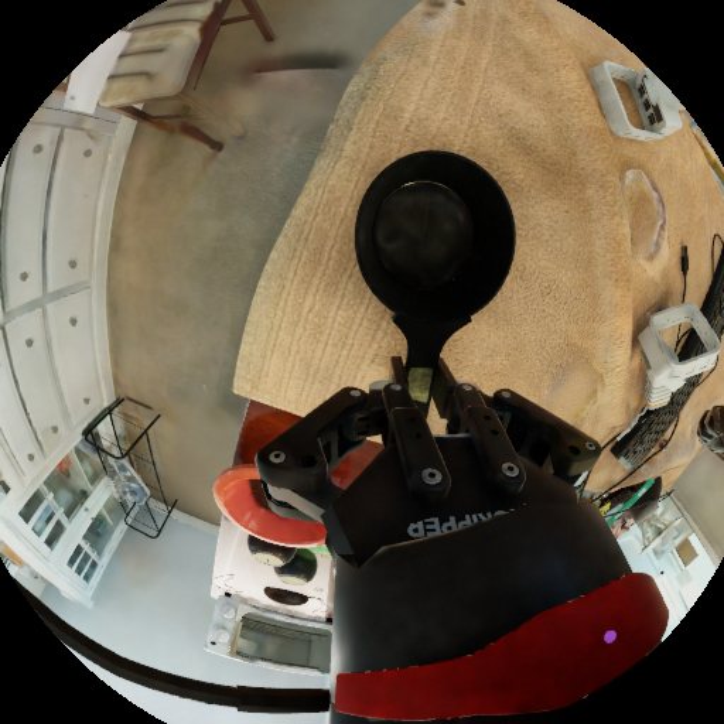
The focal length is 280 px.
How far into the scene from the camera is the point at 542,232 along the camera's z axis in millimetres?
177

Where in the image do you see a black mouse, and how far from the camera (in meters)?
[297, 600], 0.473 meters

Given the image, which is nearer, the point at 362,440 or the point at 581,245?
the point at 362,440

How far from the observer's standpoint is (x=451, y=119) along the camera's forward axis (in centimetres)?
14.3

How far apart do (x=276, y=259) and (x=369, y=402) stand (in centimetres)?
13.7

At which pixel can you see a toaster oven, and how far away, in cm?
(311, 655), 46.2 cm

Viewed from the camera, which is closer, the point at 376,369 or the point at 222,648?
the point at 376,369

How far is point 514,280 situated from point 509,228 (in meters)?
0.089

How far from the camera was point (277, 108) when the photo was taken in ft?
2.237

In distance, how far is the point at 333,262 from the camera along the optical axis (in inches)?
7.61

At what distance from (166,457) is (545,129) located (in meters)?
2.012

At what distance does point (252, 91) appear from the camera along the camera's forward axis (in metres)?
0.638

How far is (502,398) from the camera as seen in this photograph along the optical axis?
0.386ft

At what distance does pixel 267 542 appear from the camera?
11.61 inches

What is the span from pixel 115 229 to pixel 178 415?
3.207 ft

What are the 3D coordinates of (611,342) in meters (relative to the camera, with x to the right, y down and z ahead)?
(0.250, -0.019, 0.206)

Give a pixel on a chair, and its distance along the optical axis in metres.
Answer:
(193, 102), 0.406 metres

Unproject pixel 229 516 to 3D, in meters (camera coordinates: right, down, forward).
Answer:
(-0.153, 0.180, 0.270)

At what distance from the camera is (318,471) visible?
79 mm

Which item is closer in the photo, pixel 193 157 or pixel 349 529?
pixel 349 529

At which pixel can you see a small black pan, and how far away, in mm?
(443, 225), 150 mm
